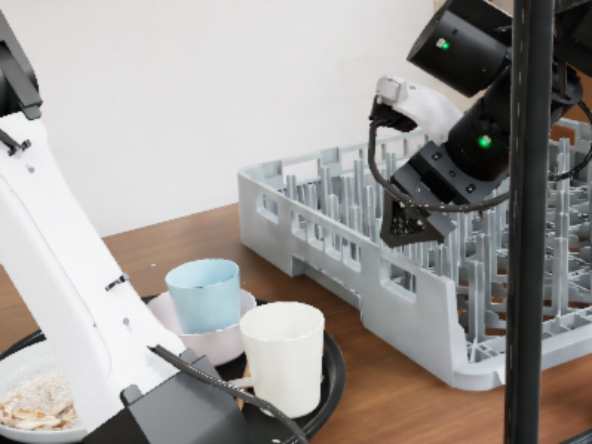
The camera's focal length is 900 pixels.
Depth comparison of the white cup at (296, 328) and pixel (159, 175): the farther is pixel (159, 175).
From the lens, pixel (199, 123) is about 133.2 cm away.
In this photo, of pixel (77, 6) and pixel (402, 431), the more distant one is pixel (77, 6).
